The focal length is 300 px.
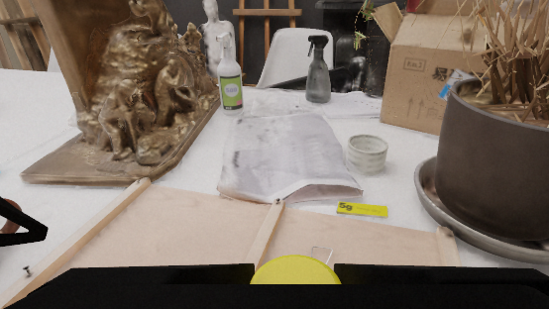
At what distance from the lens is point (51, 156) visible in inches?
26.59

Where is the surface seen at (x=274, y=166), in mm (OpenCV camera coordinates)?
(2, 26, 639)

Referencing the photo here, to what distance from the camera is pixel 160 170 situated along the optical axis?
0.632m

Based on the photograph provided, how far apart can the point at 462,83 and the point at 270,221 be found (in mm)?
394

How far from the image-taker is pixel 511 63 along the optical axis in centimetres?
39.7

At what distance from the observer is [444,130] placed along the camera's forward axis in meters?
0.472

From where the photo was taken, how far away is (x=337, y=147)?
693mm

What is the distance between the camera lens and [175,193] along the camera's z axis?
586 mm

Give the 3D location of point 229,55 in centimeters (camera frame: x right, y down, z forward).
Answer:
(-12.2, -26.9, 82.4)

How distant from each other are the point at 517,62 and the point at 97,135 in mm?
781

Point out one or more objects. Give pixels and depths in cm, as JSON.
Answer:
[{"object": "brown craggy sculpture", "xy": [116, 114], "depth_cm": 61.5}, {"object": "potted dried plant", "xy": [503, 136], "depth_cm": 37.3}, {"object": "green white bottle", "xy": [232, 74], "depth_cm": 83.3}]

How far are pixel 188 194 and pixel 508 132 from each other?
51.5 cm

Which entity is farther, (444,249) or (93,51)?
(93,51)

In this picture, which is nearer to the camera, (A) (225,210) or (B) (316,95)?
(A) (225,210)

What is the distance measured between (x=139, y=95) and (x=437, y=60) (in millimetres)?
679

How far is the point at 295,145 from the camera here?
0.685 m

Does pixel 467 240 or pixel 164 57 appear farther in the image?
pixel 164 57

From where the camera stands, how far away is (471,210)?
451mm
